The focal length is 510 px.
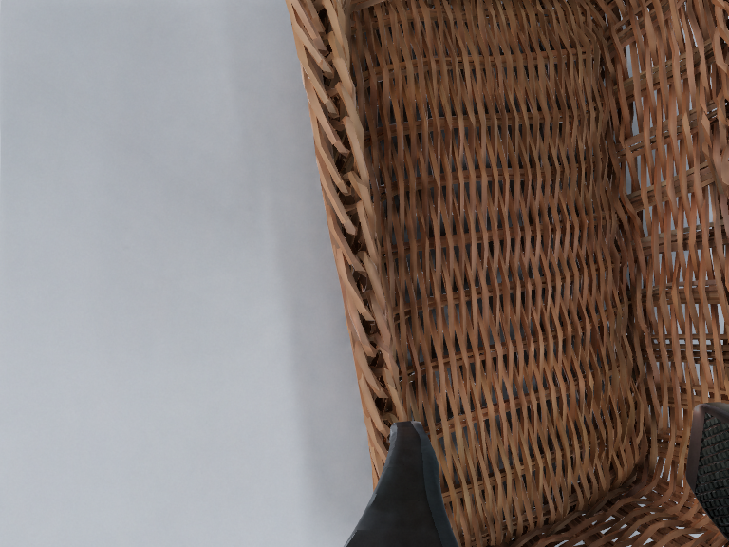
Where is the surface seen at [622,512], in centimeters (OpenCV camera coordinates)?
(12.1, 11.2, 24.2)

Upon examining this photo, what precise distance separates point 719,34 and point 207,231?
8.70 inches

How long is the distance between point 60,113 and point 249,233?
0.256ft

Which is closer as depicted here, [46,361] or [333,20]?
[333,20]

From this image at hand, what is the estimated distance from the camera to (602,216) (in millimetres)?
246

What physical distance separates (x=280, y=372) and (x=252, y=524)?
0.06m

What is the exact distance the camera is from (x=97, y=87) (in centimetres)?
18.8

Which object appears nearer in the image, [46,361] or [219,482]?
[46,361]

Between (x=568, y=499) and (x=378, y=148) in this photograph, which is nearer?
(x=378, y=148)

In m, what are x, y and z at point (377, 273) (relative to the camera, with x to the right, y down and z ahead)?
(0.004, 0.000, 0.151)

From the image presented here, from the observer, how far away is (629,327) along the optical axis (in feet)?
0.83

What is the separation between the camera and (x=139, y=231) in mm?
193

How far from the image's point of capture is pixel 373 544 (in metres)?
0.07

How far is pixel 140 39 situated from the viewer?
192 millimetres

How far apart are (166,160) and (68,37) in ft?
0.17

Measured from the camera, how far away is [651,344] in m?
0.25

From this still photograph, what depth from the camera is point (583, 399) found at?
9.31 inches

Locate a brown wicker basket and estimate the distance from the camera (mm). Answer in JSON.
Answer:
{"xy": [366, 329], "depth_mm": 163}
